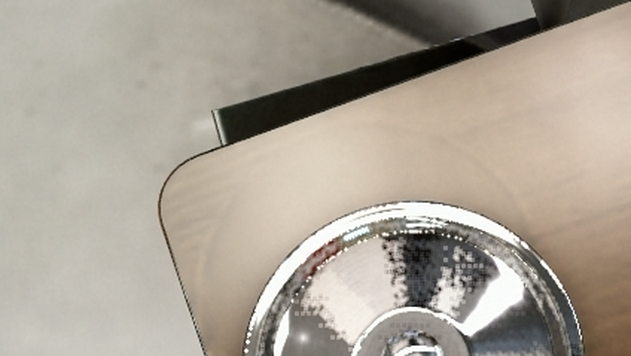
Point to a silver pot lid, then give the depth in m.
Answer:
(396, 320), 0.415 m

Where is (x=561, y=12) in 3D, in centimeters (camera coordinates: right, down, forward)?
(17.8, -11.9, 103.9)

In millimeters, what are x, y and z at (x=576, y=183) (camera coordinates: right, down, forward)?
(77, 2, 426)

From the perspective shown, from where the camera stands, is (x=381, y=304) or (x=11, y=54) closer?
(x=381, y=304)

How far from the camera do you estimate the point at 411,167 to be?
0.431 m

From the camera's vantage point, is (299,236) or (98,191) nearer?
(299,236)

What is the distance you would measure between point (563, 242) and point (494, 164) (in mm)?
31

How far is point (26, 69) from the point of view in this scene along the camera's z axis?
4.037ft

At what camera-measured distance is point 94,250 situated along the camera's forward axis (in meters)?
1.178

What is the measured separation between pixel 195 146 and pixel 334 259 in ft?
2.560

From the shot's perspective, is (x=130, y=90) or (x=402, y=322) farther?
(x=130, y=90)

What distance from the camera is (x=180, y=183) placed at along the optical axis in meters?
0.436

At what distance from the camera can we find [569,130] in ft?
1.413

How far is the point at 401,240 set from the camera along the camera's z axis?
0.424 m

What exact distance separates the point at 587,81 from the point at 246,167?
106 millimetres

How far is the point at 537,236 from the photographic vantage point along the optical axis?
422 millimetres

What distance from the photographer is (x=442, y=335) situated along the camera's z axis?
0.413m

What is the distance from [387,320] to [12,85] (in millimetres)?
865
